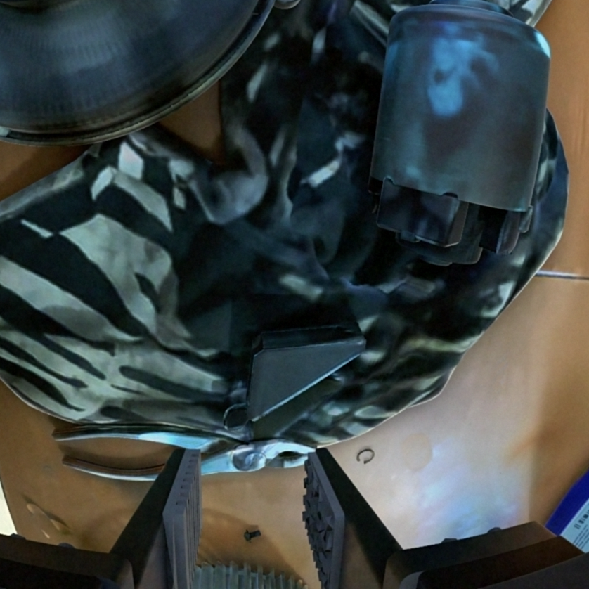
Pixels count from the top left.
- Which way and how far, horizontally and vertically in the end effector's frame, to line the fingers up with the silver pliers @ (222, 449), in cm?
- 1.3 centimetres left; 3.6 centimetres down
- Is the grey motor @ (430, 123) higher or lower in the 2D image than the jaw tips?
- higher
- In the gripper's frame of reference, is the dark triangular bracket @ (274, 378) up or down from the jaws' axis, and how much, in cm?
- 1.4 centimetres up
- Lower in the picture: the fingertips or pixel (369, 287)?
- the fingertips
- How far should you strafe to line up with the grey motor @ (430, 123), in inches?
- 2.3 inches right
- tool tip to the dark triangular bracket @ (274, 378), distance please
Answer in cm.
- around 9.3 centimetres
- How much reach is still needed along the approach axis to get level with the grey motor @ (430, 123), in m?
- around 0.014 metres
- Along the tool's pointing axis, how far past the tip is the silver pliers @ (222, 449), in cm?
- around 13.2 centimetres
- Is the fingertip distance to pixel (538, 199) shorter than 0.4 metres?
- yes
